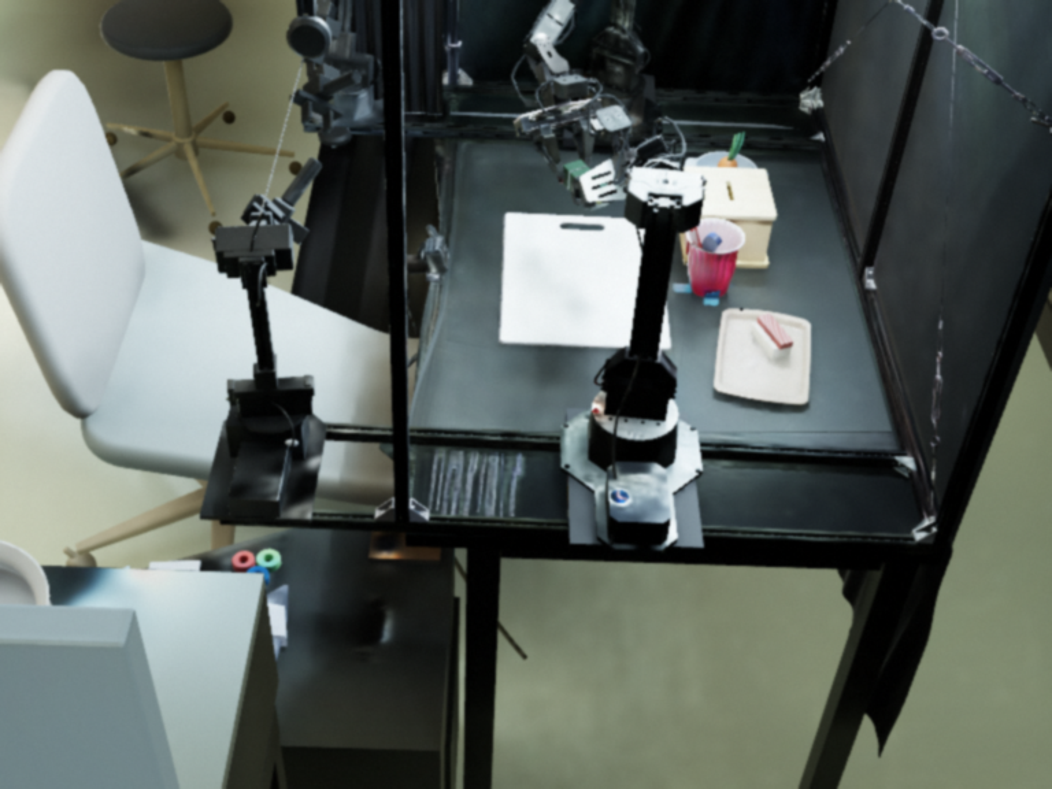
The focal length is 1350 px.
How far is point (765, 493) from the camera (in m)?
1.973
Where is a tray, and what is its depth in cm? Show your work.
Position in the image: (754, 371)
Endpoints: (716, 350), (810, 361)
Size in the image = √((810 − 716)² + (361 − 350)²) = 95 px
True size ≈ 15.2 cm
Distance from the camera = focal length × true size ÷ size in the image = 1350 × 15.2 ÷ 95 = 216.0 cm
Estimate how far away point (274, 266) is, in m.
1.724
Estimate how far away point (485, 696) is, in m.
2.194
